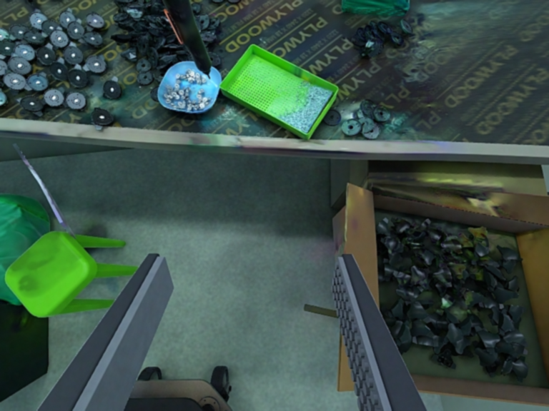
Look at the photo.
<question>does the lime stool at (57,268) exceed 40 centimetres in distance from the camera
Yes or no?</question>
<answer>yes</answer>
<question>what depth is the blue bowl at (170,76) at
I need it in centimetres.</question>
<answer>65.3</answer>
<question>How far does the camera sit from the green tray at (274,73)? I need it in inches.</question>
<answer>25.9</answer>
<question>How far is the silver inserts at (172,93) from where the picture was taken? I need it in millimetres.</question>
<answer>650</answer>
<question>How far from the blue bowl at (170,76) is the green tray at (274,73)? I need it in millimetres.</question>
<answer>260</answer>
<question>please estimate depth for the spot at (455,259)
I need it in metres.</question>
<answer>0.728</answer>
